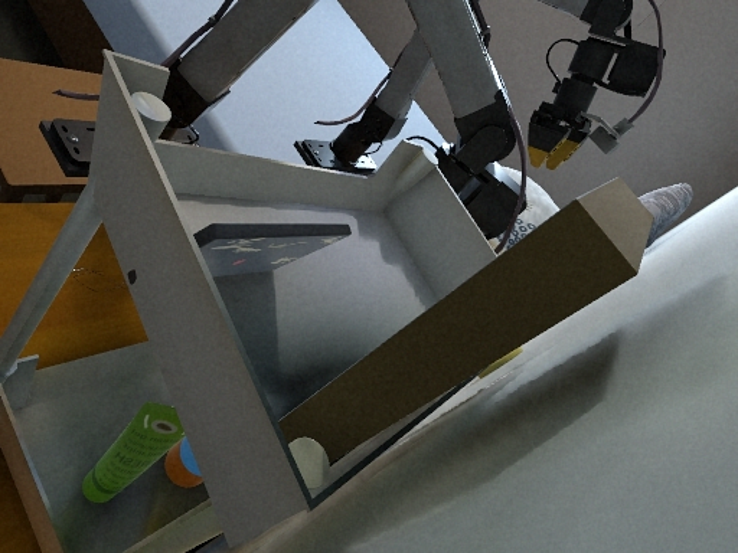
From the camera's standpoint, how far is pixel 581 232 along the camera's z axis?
0.146 m

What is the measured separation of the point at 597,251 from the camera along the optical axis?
14.5 centimetres

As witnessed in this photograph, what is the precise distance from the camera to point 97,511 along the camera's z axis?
0.413 metres

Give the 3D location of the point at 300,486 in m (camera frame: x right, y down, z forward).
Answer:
(-0.022, 0.068, 0.167)

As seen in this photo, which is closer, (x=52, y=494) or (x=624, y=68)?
(x=52, y=494)

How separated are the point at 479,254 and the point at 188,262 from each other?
269 millimetres

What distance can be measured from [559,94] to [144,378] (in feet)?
2.422

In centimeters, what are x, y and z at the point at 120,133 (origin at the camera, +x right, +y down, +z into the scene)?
(-11.2, -6.5, 23.0)

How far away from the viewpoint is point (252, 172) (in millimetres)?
337

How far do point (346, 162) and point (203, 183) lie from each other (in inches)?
29.40

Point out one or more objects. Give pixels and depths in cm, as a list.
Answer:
- green cream tube (146, 437): 35.1 cm

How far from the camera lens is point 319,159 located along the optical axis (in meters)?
0.990

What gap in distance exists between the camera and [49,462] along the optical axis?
410 mm

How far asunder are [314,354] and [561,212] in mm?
188

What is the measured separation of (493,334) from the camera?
166 mm

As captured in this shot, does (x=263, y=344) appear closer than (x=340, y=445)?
No

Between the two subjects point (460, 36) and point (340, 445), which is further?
point (460, 36)

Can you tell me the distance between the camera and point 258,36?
559 mm
